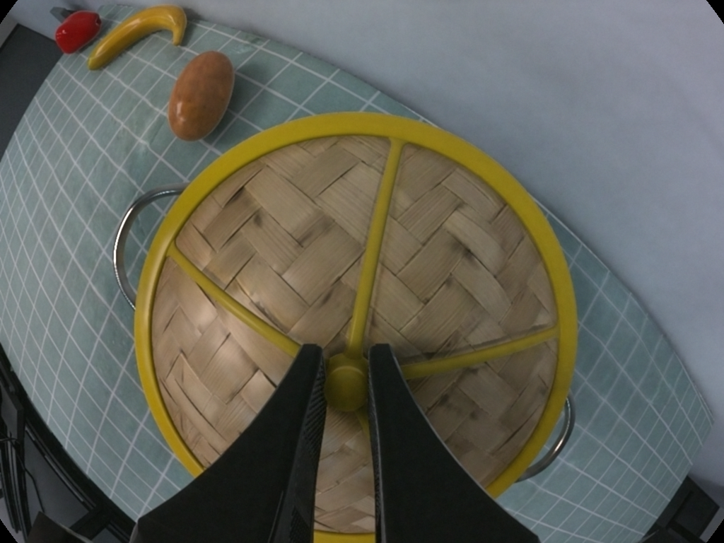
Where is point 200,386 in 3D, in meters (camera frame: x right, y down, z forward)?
(-0.067, 0.048, 0.107)

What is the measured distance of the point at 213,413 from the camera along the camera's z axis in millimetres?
106

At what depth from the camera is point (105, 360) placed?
9.12 inches

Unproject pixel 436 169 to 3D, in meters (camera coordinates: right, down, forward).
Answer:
(0.031, -0.042, 0.118)

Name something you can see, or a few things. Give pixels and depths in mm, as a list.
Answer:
- silver metal pot [119, 249]: 156 mm
- yellow banana [121, 32]: 219 mm
- orange brown oval food [201, 92]: 193 mm

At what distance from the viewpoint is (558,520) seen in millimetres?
223

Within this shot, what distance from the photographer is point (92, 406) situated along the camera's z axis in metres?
0.23

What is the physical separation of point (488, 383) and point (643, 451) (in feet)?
1.34

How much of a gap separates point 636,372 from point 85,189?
26.73 inches

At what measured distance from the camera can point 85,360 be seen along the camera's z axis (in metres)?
0.23

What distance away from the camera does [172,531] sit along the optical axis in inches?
1.03

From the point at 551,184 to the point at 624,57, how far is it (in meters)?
0.14

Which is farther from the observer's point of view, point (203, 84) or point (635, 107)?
point (203, 84)

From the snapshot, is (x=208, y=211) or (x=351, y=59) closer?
(x=208, y=211)

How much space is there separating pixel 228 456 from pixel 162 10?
0.46m

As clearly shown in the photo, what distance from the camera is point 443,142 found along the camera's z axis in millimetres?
121

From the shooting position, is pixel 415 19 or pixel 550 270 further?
pixel 415 19

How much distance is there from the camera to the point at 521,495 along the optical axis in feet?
0.74
